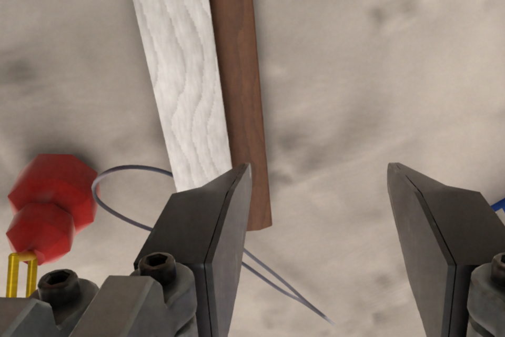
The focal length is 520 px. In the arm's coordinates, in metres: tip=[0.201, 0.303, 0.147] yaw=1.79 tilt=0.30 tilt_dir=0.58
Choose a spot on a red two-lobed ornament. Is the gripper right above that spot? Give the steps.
Red two-lobed ornament: at (66, 208)
Where the gripper would land: (295, 64)
Offset right in the image: about -0.086 m
Offset up in the image: about -0.036 m
Image right, in the arm's axes = (cos(yaw), sin(yaw)) = (cos(1.79), sin(1.79)) = (-0.217, 0.976)
Image up, in the arm's axes = (-sin(yaw), cos(yaw)) = (-0.976, -0.217)
Move = offset right * image right + offset up * image up = -0.086 * (-0.217, 0.976) + (-0.036) * (-0.976, -0.217) = (0.054, -0.076) m
Target = tip + move = (0.201, 0.303) + (0.054, -0.076) = (0.255, 0.227) m
Length of the move = sqrt(0.054^2 + (-0.076)^2) = 0.093 m
Lined up (within 0.02 m)? 0.093 >= 0.02, so no
